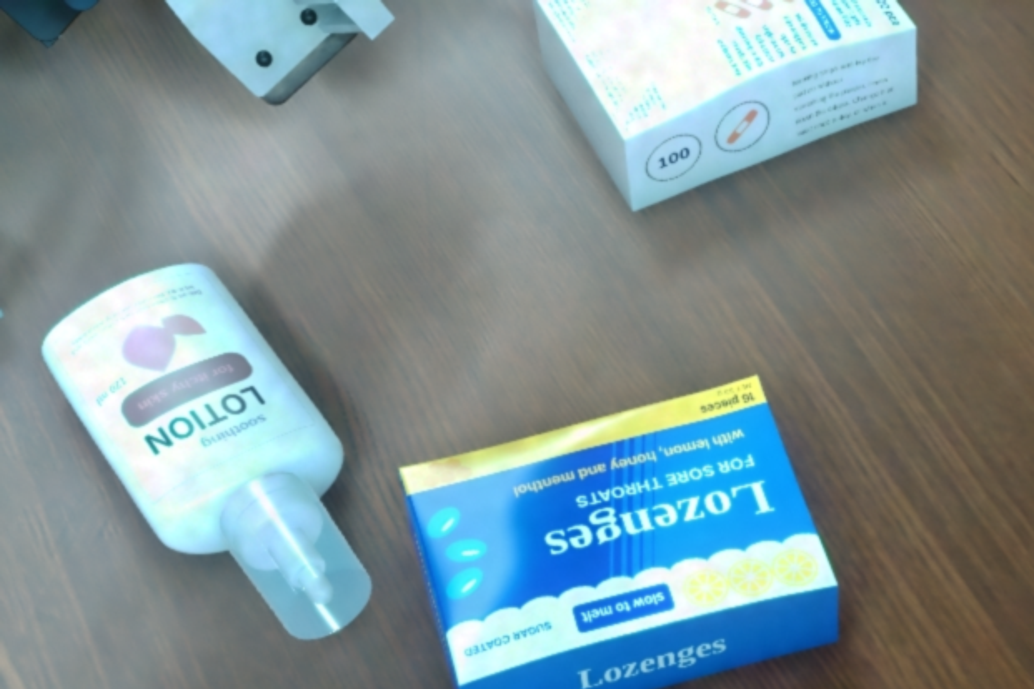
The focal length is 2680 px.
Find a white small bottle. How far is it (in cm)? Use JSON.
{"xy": [233, 420], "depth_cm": 81.2}
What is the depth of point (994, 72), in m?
0.921
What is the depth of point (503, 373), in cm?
85.7
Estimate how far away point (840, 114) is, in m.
0.902
